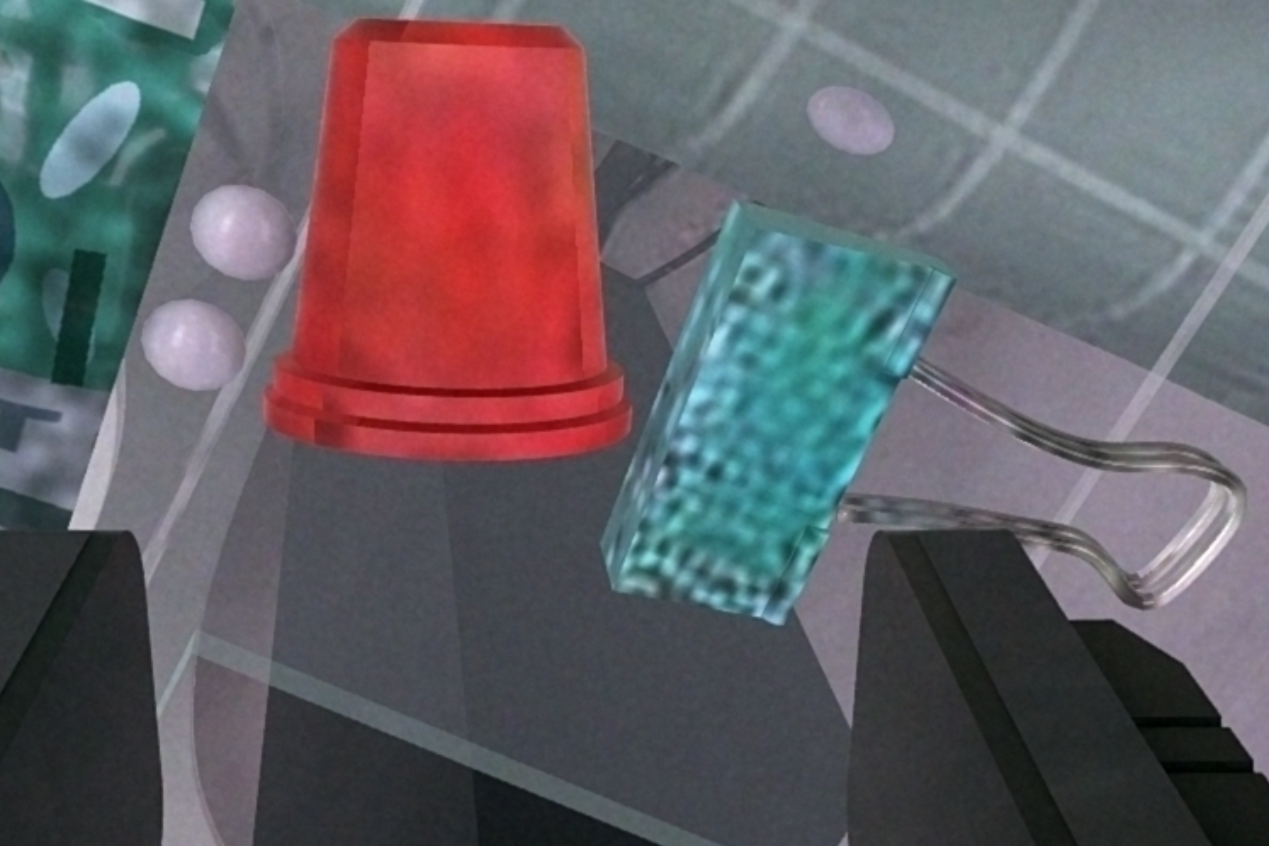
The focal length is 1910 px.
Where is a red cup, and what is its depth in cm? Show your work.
Pixel: (410, 344)
Edges: (445, 460), (462, 22)
Size in pixels = sqrt((462 - 445)^2 + (460 - 22)^2) = 438 px
Real size: about 3.2 cm
Depth = focal length * real size / size in pixels = 1910 * 3.2 / 438 = 14.0 cm
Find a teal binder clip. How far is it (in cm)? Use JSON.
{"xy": [816, 359], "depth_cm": 16.4}
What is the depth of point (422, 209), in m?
0.14
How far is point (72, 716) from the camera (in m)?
0.09
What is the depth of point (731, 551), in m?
0.17
